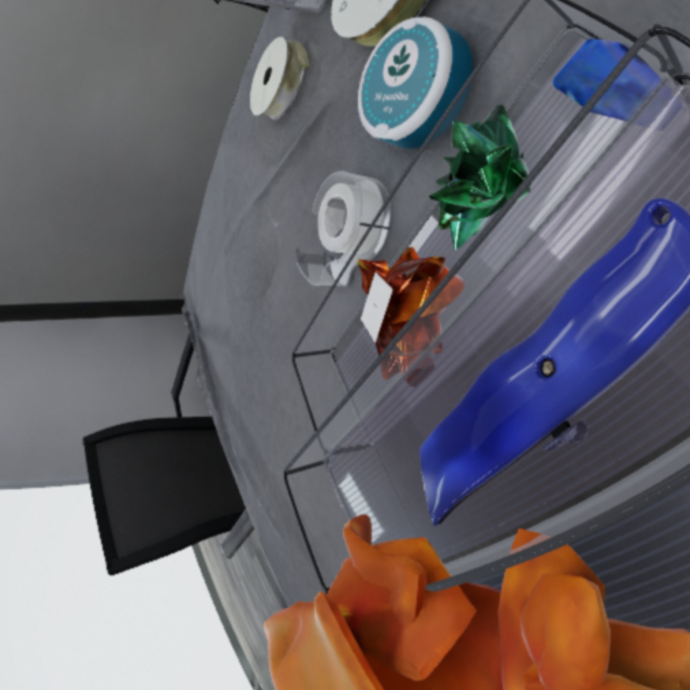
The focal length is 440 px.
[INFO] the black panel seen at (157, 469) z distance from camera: 116.8 cm.
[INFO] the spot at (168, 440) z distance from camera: 124.1 cm.
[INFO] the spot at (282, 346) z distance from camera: 38.2 cm.
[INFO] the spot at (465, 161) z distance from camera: 17.3 cm.
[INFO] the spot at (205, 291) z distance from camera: 58.4 cm.
